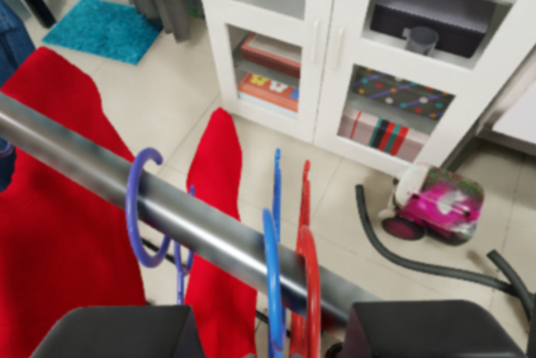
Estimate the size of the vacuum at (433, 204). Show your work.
Real span ≈ 22.0 cm
Opposite edges: (421, 238), (446, 170)
Apparent span = √((446 - 421)² + (238 - 170)²) = 72 px
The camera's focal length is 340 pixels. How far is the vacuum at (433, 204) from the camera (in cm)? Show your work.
Depth = focal length × real span / apparent span = 340 × 22.0 / 72 = 103.9 cm
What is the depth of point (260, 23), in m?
0.95
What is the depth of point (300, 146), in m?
1.33
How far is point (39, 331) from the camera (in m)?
0.29
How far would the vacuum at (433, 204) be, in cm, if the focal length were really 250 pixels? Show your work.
Depth = focal length × real span / apparent span = 250 × 22.0 / 72 = 76.4 cm
